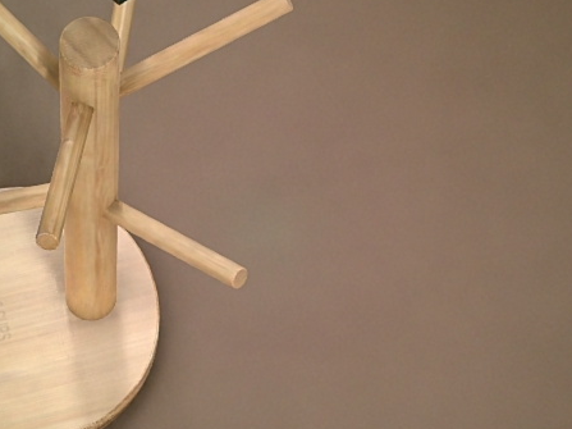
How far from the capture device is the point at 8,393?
146.7 cm

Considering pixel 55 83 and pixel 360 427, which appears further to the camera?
pixel 360 427

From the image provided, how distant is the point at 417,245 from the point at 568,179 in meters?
0.085

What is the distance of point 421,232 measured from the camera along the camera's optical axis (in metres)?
1.524

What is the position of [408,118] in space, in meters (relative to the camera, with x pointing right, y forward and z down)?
(0.062, 1.547, -0.048)

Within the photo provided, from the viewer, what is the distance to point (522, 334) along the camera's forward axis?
4.940ft

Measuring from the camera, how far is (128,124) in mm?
1539

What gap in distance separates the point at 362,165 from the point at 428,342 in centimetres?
9.8

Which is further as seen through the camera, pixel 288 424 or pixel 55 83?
pixel 288 424

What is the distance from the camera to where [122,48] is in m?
1.383

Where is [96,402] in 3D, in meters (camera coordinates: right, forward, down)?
(-0.091, 1.467, 0.090)

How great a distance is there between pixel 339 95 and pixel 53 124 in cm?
14.5

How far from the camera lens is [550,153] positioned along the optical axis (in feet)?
5.066

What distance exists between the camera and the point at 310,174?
1533mm

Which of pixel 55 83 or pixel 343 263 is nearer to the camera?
pixel 55 83

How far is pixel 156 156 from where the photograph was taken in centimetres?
153.3

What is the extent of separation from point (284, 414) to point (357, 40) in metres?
0.204

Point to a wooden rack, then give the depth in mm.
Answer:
(14, 322), 1481 mm
